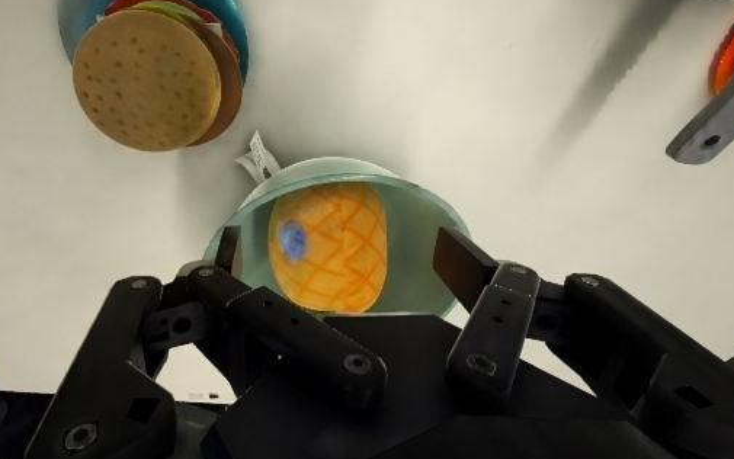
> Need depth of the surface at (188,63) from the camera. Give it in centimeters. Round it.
14cm.
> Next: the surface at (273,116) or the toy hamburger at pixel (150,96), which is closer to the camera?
The toy hamburger at pixel (150,96).
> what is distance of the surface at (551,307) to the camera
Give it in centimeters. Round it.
13cm.
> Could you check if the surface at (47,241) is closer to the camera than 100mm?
Nope.
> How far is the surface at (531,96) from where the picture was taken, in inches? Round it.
11in.
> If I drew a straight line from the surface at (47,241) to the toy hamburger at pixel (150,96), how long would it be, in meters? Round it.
0.21m.
